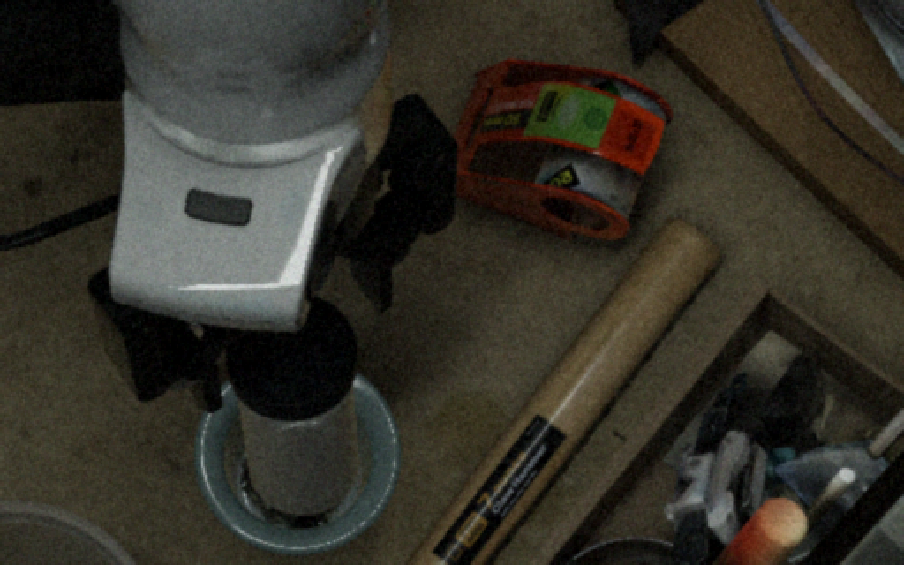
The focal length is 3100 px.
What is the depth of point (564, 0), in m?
1.368
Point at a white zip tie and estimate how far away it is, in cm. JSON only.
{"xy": [881, 128], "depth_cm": 133.5}
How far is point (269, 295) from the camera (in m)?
0.979
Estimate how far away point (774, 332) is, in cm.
132.5
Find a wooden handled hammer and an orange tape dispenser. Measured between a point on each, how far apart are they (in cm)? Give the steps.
Wooden handled hammer: pixel (470, 528), depth ≈ 127.8 cm
Orange tape dispenser: pixel (585, 150), depth ≈ 127.0 cm
Difference in the image plane ≈ 16.3 cm
Depth difference = 127.8 - 127.0 = 0.8 cm
Straight-line distance = √(difference in the image plane² + depth difference²) = √(16.3² + 0.8²) = 16.3 cm
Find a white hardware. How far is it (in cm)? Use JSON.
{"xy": [708, 472], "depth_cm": 126.6}
